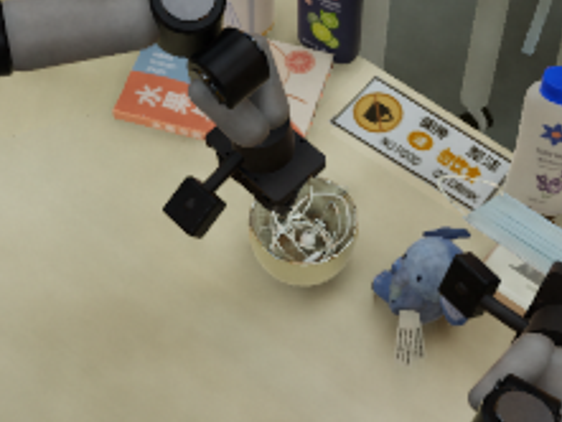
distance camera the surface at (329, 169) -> About 4.8 feet.
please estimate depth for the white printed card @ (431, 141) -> About 4.9 feet.
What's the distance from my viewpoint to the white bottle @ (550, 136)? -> About 4.3 feet.
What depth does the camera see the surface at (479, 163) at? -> About 4.8 feet.
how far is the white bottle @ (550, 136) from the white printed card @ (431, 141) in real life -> About 0.6 feet.
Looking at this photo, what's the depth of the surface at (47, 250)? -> About 4.6 feet.
